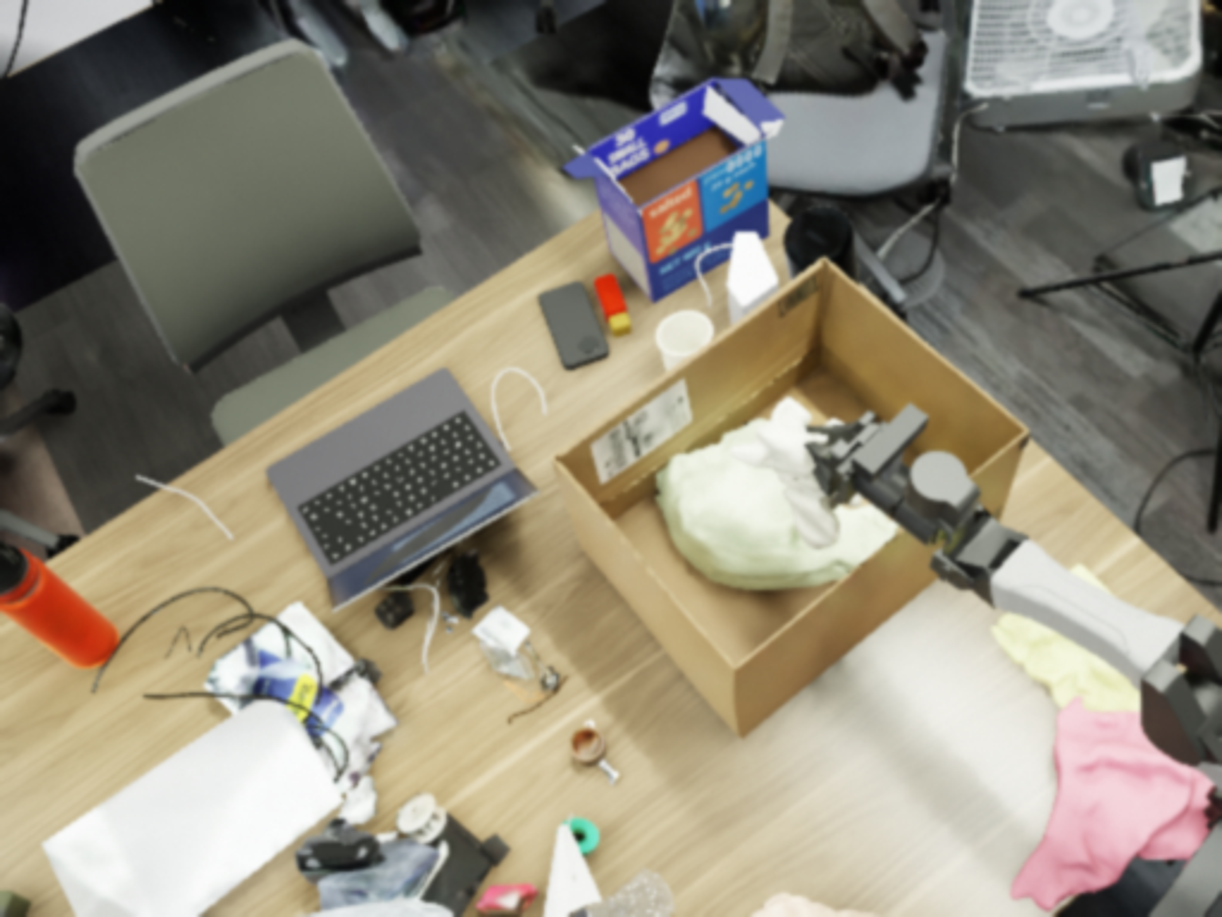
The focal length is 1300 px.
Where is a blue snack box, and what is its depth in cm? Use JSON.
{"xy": [679, 189], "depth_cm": 184.1}
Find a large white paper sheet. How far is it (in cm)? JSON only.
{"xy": [230, 786], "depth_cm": 161.7}
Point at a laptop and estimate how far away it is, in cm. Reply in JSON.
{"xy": [359, 495], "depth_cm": 188.7}
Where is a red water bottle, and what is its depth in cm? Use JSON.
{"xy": [25, 576], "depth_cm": 161.6}
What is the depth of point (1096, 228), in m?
2.824
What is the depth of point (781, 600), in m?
1.746
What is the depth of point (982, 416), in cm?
160.6
